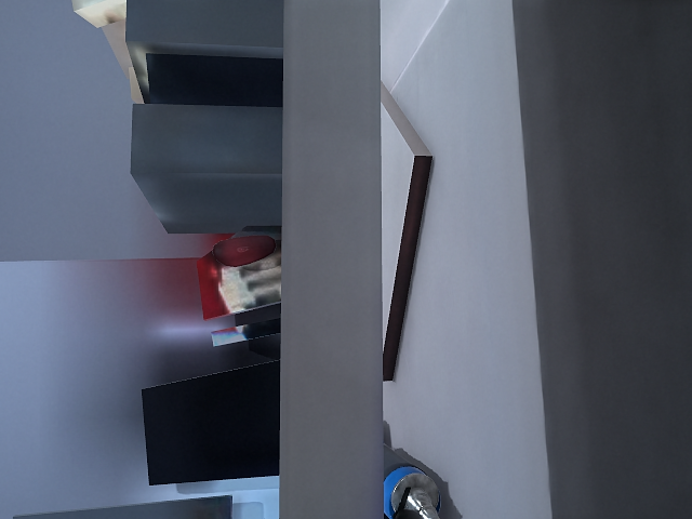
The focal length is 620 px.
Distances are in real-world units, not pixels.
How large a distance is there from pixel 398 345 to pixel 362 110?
1.390 feet

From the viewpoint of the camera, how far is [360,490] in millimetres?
72

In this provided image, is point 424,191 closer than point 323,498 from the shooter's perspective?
No

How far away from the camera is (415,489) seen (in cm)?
38.3

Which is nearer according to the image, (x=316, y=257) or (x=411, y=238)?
(x=316, y=257)

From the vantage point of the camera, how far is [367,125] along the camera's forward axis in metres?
0.076

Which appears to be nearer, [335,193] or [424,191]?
[335,193]

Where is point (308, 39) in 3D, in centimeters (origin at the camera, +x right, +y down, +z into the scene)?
(-0.5, -2.8, 7.7)

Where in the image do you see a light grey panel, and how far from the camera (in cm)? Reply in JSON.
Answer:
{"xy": [330, 152], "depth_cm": 7.6}

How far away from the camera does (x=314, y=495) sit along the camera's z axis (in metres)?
0.072

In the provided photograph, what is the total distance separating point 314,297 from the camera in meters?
0.074

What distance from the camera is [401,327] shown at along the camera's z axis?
47.9 centimetres

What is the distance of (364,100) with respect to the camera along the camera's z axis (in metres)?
0.076

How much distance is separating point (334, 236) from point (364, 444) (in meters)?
0.025

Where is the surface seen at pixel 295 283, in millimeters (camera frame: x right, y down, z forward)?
(-6, 3, 74)

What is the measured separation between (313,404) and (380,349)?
0.010 m

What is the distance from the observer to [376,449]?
72mm
